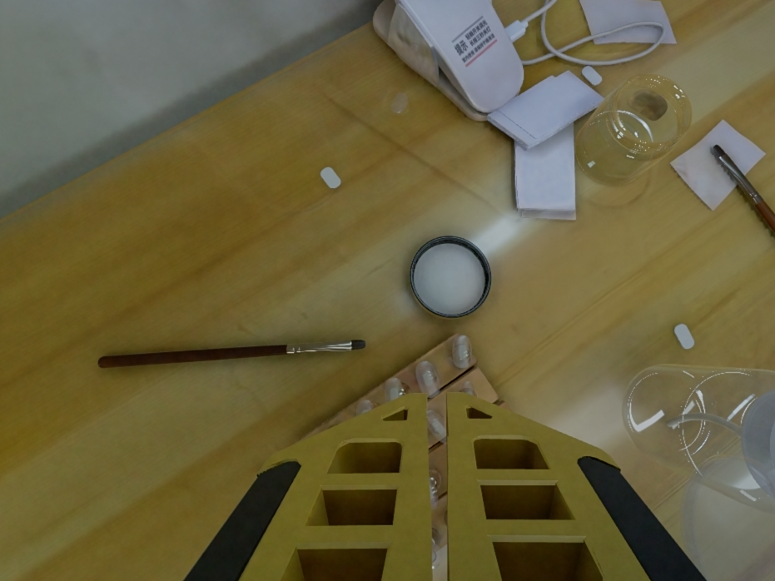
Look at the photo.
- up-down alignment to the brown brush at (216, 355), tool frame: down 92 mm
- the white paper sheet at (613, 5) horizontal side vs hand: right
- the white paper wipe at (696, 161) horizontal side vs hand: right
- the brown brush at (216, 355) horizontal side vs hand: left
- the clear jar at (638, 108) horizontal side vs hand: right
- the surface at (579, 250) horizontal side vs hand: right
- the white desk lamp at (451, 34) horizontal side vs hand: right
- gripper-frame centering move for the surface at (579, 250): right 94 mm, down 51 mm
